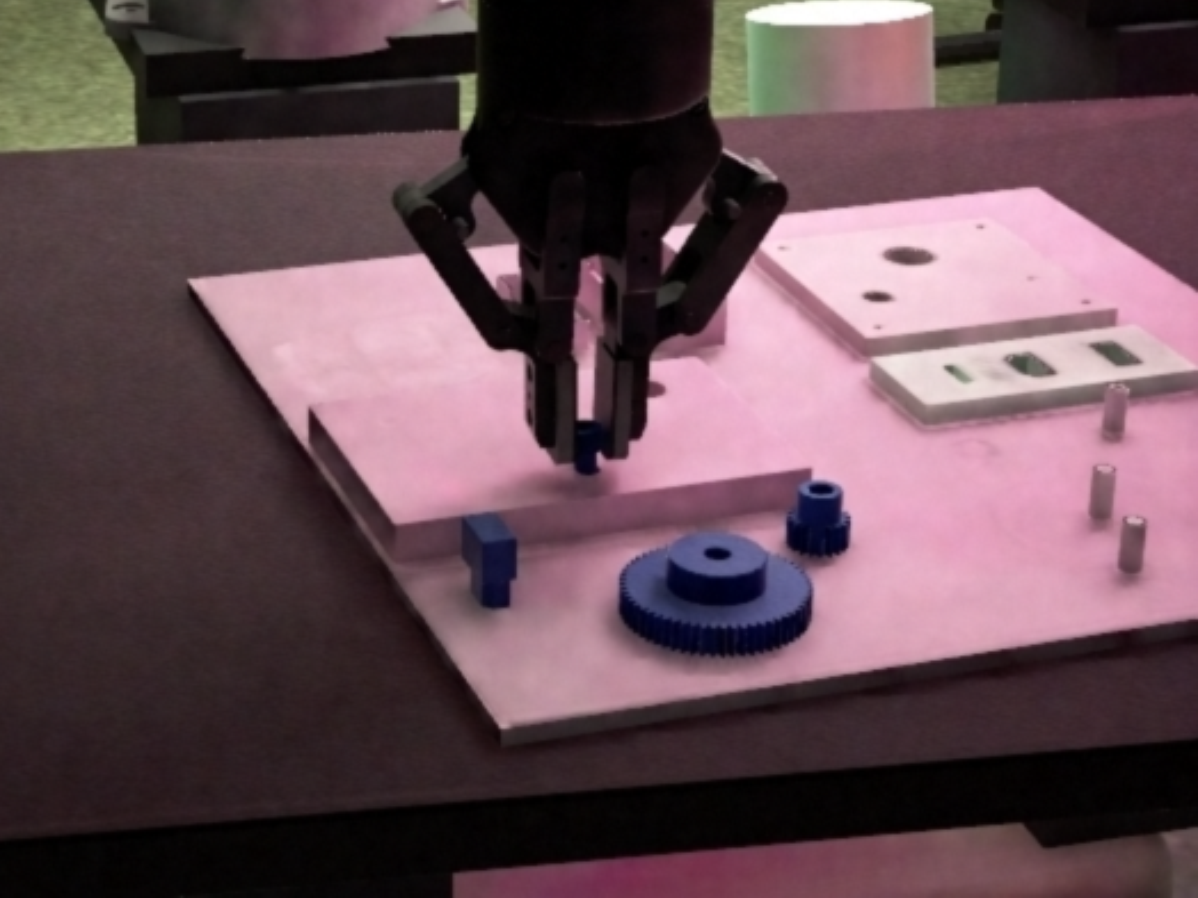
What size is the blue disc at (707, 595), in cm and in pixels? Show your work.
True span ≈ 6.0 cm
Opposite edges: (620, 595), (813, 595)
Span in pixels = 813 − 620 = 193 px
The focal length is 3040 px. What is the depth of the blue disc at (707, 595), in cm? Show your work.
Distance = focal length × true span ÷ span in pixels = 3040 × 6.0 ÷ 193 = 94.5 cm
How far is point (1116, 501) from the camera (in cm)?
104.0
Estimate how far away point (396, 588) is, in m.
0.982
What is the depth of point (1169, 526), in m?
1.022
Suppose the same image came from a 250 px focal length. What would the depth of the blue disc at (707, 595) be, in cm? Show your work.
Distance = focal length × true span ÷ span in pixels = 250 × 6.0 ÷ 193 = 7.8 cm
